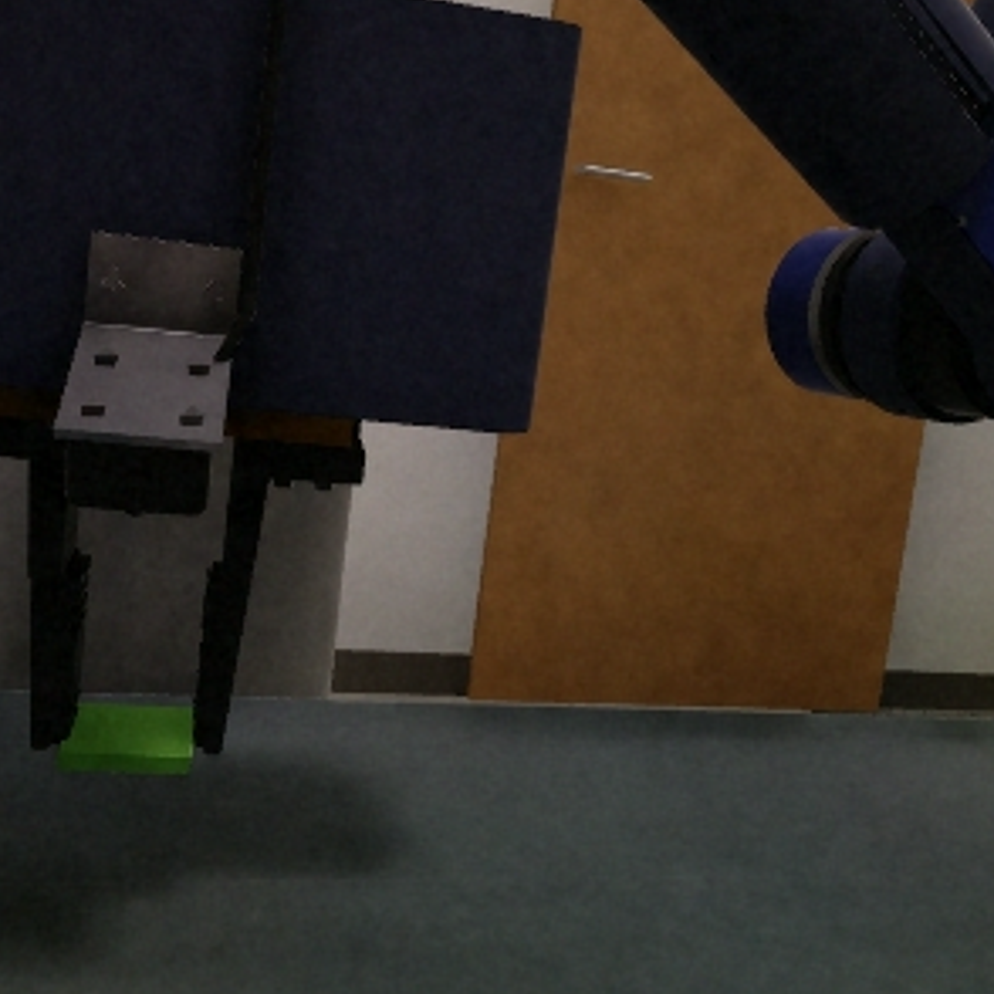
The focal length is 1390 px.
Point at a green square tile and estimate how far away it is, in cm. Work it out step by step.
Pixel: (113, 731)
Edge pixels: (71, 736), (192, 741)
Apparent span = sqrt((192 - 71)**2 + (741 - 736)**2) = 121 px
Real span ~ 2.5 cm
Depth = focal length * real span / apparent span = 1390 * 2.5 / 121 = 28.7 cm
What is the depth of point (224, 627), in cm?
29.3
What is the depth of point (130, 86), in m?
0.26
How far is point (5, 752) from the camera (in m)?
0.36
